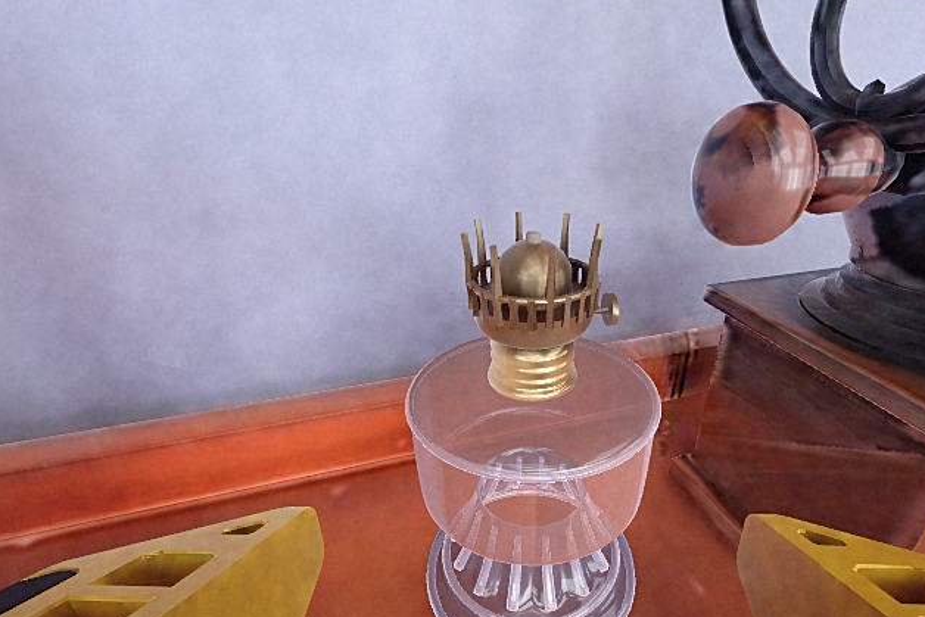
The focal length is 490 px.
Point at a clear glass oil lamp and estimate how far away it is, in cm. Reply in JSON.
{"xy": [514, 513], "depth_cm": 11.0}
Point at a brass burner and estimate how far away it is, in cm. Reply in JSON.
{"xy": [526, 324], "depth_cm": 10.6}
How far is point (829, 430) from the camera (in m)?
0.138
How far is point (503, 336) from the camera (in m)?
0.109
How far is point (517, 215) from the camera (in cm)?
12.3
